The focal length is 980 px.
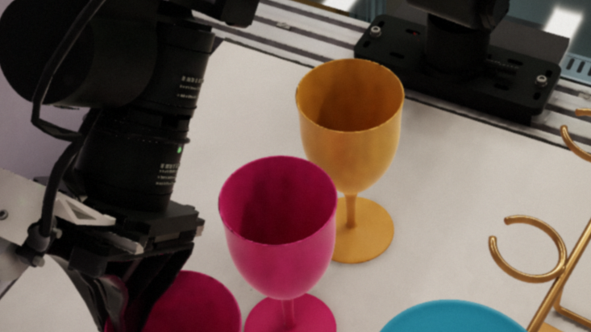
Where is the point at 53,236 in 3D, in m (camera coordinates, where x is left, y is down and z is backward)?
(0.117, 0.034, -0.475)

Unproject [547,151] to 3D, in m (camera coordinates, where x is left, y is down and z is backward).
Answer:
(-0.238, -0.013, -0.924)

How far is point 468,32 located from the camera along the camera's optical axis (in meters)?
0.917

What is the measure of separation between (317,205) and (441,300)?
33.2 centimetres

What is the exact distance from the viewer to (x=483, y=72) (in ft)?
3.166

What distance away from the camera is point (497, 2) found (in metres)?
0.866

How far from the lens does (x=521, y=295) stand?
2.679ft

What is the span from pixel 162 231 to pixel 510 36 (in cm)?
58.1

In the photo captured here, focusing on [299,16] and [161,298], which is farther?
[299,16]

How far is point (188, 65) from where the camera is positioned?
0.532 m

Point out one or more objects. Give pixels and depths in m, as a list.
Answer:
- gold wine glass rack (548, 302): 0.411 m
- yellow wine glass (350, 114): 0.816 m
- pink wine glass (298, 226): 0.752 m

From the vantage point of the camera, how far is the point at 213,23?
42.62 inches

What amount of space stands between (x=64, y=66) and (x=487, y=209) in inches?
20.13

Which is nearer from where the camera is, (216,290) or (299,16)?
(216,290)

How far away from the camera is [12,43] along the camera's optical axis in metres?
0.474

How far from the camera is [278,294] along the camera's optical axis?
70.6 cm

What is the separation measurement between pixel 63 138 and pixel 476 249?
50.2 centimetres

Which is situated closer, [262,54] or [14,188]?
[14,188]
